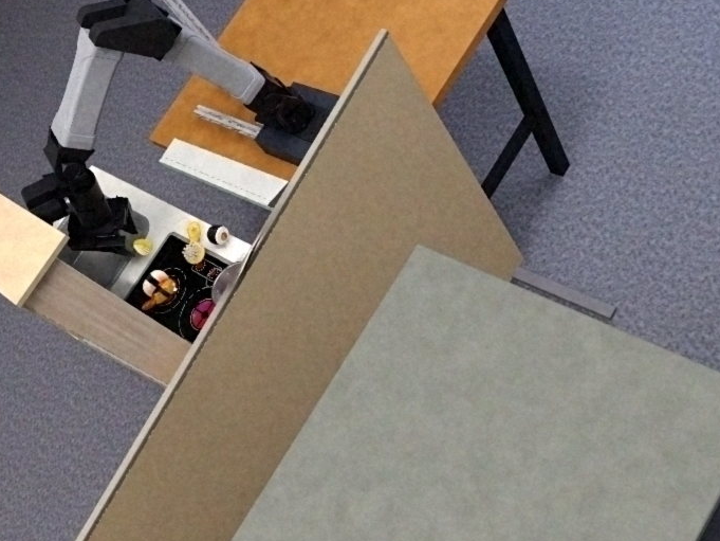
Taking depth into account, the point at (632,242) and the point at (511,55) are 0.51 metres apart.
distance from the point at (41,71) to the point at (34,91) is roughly 0.10 metres
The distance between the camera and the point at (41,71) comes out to 3.19 metres.
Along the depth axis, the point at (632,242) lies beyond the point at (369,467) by 0.97 metres.
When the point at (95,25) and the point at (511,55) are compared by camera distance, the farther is the point at (511,55).
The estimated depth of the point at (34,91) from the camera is 3.15 metres.
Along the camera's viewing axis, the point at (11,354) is 2.56 metres out.
